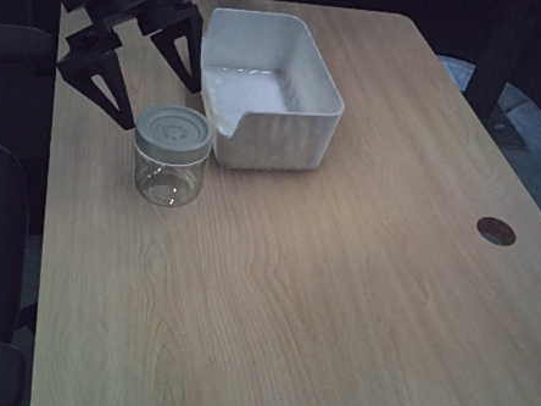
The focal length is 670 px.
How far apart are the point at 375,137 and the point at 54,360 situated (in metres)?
0.517

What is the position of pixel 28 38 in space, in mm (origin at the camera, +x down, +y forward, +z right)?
(-237, 970, -348)

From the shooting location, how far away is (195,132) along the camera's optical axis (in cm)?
69.8

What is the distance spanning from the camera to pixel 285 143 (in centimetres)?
77.1

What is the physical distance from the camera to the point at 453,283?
72.1cm

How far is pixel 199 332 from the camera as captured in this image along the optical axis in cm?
61.0

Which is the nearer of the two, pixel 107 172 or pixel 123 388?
pixel 123 388

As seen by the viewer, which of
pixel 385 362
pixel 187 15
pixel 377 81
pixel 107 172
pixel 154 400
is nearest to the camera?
pixel 154 400

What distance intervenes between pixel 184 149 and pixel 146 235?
0.323 feet

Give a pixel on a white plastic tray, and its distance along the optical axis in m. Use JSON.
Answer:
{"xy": [295, 121], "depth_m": 0.747}

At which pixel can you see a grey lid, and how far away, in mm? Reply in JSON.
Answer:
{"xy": [161, 131], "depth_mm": 688}

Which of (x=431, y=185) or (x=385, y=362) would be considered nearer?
(x=385, y=362)

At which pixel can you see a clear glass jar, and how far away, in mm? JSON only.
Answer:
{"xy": [176, 178], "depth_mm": 683}

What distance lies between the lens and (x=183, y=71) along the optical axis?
72.0 centimetres

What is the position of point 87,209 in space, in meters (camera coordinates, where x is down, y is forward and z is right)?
(0.006, 0.696, -0.190)

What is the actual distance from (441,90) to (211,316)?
588mm

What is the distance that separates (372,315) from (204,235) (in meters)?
0.191

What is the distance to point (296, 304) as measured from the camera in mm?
657

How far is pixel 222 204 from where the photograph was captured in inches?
29.21

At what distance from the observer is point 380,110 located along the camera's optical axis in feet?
3.128
